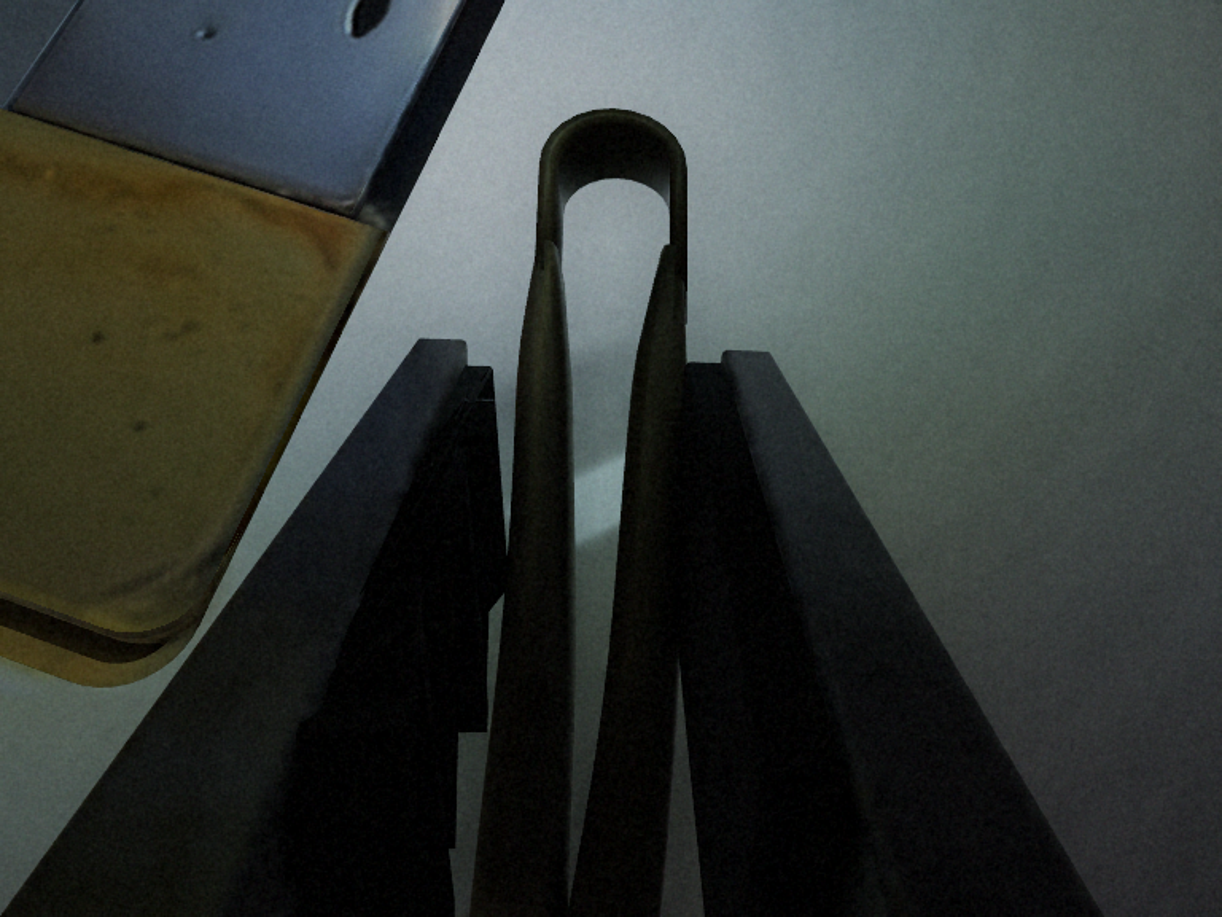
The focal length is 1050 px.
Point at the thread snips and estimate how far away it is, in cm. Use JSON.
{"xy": [645, 675], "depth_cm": 7.8}
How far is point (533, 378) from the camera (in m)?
0.09
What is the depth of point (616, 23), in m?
0.15
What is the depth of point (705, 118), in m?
0.14
